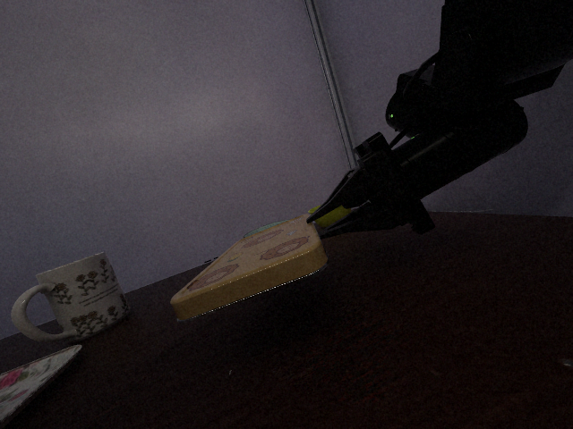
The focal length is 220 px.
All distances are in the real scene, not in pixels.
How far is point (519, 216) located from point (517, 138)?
0.153 meters

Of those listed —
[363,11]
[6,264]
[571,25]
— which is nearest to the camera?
[571,25]

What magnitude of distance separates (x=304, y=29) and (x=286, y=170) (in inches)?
17.51

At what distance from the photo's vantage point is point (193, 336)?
25.1cm

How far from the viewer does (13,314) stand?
29.5 cm

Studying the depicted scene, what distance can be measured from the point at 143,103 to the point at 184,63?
16.1 centimetres

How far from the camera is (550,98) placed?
0.277 metres

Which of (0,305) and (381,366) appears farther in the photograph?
(0,305)

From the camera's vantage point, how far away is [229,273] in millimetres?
166

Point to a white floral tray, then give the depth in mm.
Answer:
[20, 390], 250 mm

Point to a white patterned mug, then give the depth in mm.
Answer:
(77, 284), 343 mm

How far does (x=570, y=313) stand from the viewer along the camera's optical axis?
135 millimetres

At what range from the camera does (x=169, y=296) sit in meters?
0.424

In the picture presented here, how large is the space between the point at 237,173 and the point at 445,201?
0.533 m

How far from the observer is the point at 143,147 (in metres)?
0.604

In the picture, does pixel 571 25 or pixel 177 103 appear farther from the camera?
pixel 177 103

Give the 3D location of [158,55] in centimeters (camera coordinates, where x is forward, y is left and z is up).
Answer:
(60.1, 35.2, 43.9)

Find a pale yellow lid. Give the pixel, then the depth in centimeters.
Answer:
(266, 256), 17.2 centimeters

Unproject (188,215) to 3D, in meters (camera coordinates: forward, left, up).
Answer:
(0.636, 0.286, -0.004)

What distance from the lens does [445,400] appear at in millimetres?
112
